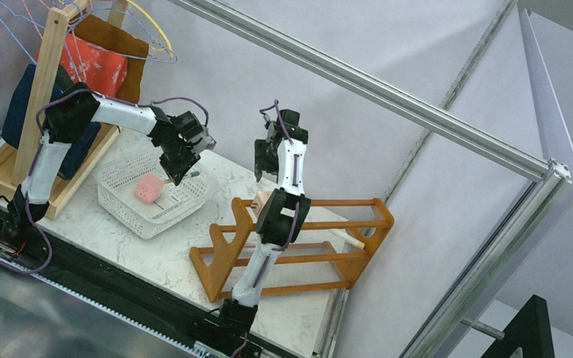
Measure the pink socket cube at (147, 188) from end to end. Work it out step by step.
Real size ≈ 8.3 cm
Edge pixels: (141, 199), (156, 176)
Size in the image = sqrt((156 - 141)^2 + (199 - 176)^2) = 27 px
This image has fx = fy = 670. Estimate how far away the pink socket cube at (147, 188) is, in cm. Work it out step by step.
Distance from the camera = focal length * real size / size in the image = 670 * 8.3 / 27 = 206.0 cm
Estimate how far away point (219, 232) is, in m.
1.81
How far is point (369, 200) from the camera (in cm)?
200.4
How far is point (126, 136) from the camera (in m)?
2.29
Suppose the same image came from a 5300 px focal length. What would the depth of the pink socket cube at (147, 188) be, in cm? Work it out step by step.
Distance from the camera = focal length * real size / size in the image = 5300 * 8.3 / 27 = 1629.3 cm
